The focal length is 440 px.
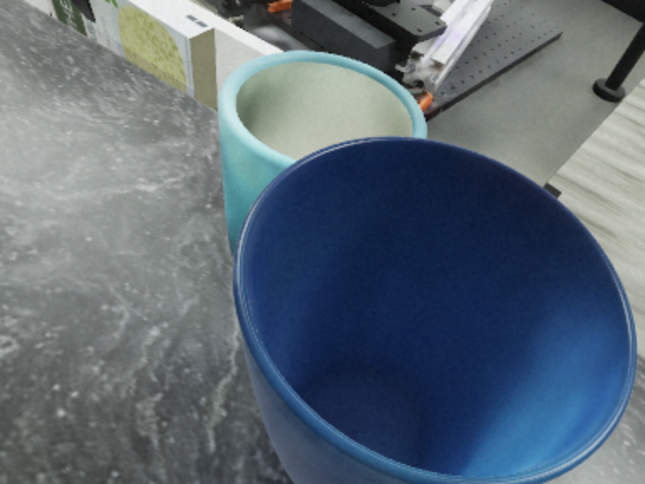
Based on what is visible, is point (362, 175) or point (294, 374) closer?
point (362, 175)

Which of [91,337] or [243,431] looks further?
[91,337]

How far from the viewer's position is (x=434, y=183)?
12.6cm

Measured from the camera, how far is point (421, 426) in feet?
0.59

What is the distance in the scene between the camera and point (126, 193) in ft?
0.83

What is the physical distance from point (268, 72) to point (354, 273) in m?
0.10

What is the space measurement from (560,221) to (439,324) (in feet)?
0.22

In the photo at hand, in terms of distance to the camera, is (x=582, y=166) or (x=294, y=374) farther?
(x=582, y=166)

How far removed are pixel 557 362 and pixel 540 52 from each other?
76.4 cm

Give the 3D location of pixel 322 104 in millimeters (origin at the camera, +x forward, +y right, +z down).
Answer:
(221, 2, -67)

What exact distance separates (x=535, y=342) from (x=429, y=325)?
5.0 cm

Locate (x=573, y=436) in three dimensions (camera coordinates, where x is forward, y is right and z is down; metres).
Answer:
(0.078, 0.048, 0.038)

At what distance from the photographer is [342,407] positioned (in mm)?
184

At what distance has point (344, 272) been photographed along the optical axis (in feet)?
0.50

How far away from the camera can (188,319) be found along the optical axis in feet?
0.69

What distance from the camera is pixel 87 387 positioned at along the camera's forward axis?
18.8cm

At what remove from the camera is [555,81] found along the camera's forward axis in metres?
0.66
